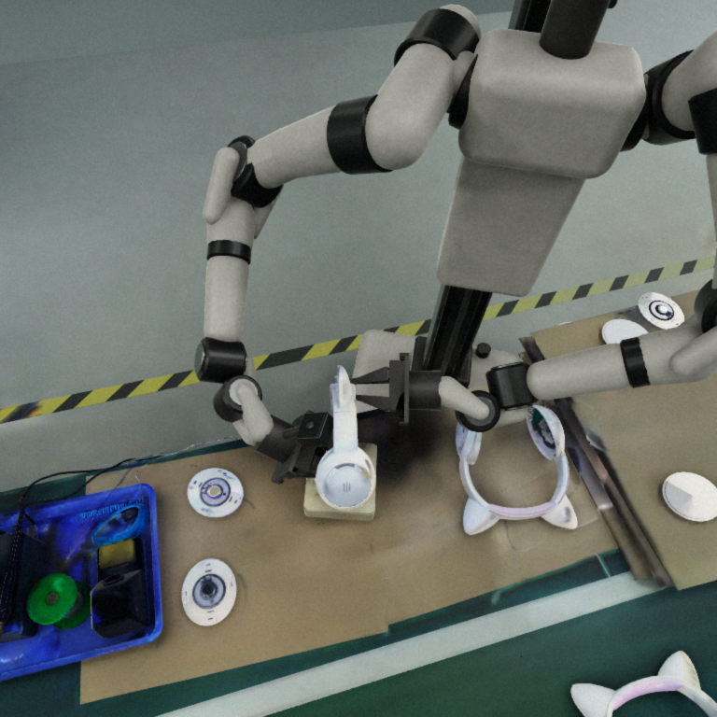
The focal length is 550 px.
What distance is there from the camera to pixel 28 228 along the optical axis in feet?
6.753

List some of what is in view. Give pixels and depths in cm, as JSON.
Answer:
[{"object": "blue tray", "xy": [38, 656], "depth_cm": 72.9}, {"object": "black block", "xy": [108, 611], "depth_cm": 69.9}, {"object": "white speaker disc", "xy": [214, 583], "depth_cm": 78.1}, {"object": "white headphones", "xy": [345, 475], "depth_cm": 71.0}]

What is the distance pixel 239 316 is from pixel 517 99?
45.5 cm

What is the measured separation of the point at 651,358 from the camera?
66.9 centimetres

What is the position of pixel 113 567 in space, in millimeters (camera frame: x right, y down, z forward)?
(-346, 294, 776)

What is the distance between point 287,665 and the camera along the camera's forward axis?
739 millimetres

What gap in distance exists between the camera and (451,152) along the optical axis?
7.819 feet

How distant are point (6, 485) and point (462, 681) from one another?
139.4cm

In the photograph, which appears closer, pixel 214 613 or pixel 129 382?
pixel 214 613

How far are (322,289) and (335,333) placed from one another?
194mm

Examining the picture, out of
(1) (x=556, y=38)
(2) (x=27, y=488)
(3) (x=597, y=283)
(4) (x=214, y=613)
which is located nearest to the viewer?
(1) (x=556, y=38)

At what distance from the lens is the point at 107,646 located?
714 millimetres

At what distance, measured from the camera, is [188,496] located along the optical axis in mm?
847

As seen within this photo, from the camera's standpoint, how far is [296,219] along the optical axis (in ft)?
7.007

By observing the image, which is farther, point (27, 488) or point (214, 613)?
point (27, 488)

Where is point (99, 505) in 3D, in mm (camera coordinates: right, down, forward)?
(-391, 222, 829)

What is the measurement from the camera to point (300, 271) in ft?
6.565

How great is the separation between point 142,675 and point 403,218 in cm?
179.3
